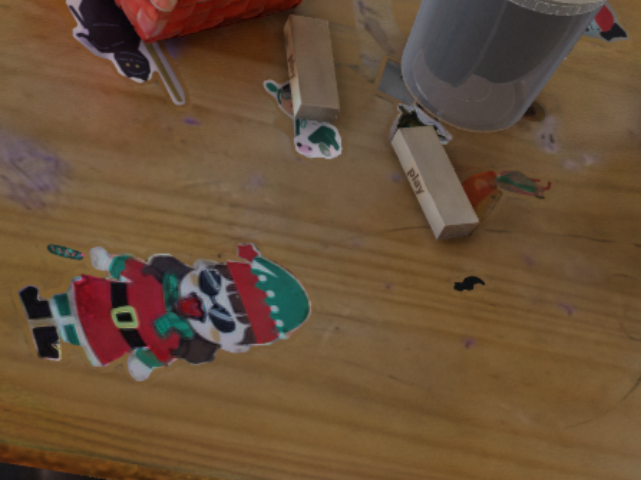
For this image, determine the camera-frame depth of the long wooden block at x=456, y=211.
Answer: Around 134 cm.
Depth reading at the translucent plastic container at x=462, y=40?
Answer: That's 135 cm.
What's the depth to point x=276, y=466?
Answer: 121 cm or so.
